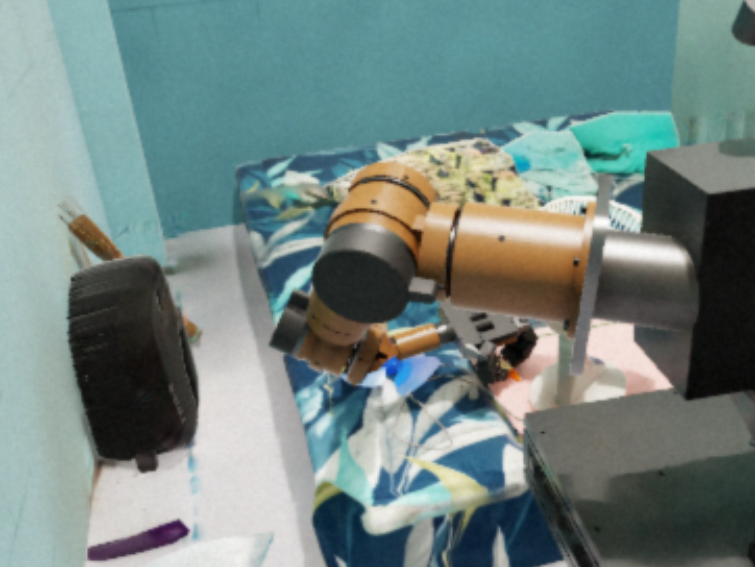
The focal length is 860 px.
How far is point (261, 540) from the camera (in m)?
1.575
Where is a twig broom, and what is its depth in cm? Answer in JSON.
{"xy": [86, 232], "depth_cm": 222.1}
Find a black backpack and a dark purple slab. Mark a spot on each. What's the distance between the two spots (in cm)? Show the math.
Black backpack: pixel (124, 317), depth ≈ 190.5 cm
Dark purple slab: pixel (124, 545), depth ≈ 180.1 cm
Gap in the image plane ≈ 48.5 cm
Depth gap = 190.5 - 180.1 = 10.4 cm
Total distance = √(gap in the image plane² + depth gap²) = √(48.5² + 10.4²) = 49.6 cm
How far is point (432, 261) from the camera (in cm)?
101.3
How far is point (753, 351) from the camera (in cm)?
102.7
